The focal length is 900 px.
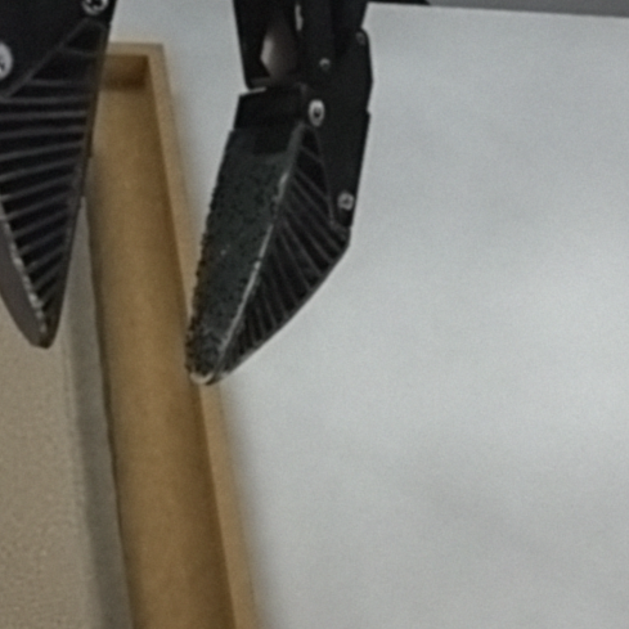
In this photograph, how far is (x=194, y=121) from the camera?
0.436 m

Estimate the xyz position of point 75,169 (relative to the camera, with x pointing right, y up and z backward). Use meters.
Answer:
(-0.048, 0.029, -0.177)

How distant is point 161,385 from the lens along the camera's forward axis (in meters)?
0.353

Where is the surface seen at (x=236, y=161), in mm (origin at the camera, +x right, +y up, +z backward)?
(-20, 40, -231)

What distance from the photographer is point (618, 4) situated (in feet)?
6.371

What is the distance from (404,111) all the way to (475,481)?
0.202 metres

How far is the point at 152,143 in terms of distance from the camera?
412 mm

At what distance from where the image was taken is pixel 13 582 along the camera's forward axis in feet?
0.922

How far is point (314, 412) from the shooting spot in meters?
0.376

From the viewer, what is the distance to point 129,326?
0.362m

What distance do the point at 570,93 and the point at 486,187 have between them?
0.321ft

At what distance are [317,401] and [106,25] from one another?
0.742 ft

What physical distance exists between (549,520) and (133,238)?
0.210 meters

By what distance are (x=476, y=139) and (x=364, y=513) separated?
0.219 metres

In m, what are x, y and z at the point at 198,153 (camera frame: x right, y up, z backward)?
(-0.056, 0.077, -0.427)

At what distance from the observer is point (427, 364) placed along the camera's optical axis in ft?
1.322

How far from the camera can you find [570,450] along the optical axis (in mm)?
401
